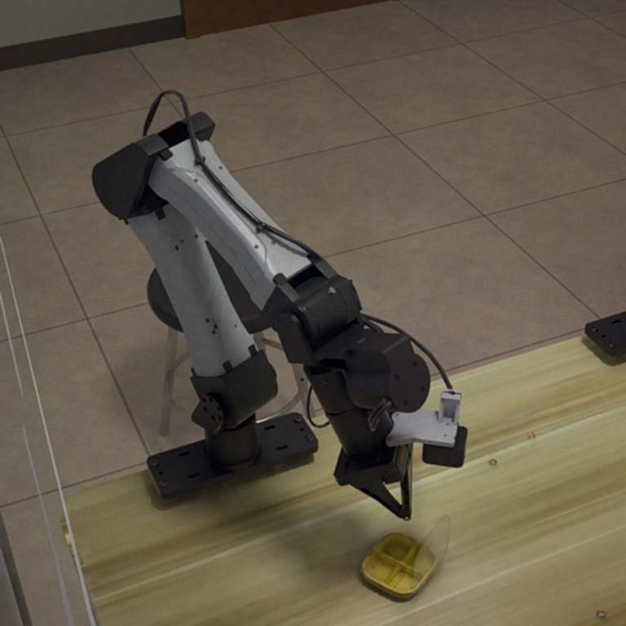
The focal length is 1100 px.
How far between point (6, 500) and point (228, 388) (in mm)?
1326

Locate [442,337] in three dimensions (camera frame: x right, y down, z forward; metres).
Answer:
(0.326, 0.063, 2.769)

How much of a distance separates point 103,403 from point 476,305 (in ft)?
3.261

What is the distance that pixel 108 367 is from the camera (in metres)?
2.718

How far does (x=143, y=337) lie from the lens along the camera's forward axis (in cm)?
281.6

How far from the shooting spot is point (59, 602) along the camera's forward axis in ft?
6.950

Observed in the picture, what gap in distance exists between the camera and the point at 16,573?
1.583 metres

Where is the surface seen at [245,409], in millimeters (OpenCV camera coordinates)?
(-74, 107, 1213)

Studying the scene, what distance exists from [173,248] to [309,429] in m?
0.310

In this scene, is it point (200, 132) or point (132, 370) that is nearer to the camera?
point (200, 132)

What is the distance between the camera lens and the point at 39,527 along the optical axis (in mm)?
2282

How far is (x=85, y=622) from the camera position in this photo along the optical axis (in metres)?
2.078

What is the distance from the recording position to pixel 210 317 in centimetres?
119.0

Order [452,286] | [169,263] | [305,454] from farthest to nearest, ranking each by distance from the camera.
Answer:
[452,286], [305,454], [169,263]

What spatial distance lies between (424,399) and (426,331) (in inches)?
69.46

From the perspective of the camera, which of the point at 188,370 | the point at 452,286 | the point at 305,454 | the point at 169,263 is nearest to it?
the point at 169,263

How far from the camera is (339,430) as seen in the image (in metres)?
1.102

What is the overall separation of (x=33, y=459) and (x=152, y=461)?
1.241m

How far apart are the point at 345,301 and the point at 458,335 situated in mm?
1745

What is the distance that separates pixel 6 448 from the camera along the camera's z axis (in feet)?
8.153

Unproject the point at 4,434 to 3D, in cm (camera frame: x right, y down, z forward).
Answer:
(-71.0, 28.0, 252.4)

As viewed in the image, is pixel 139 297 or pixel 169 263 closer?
pixel 169 263

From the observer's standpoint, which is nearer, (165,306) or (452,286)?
(165,306)
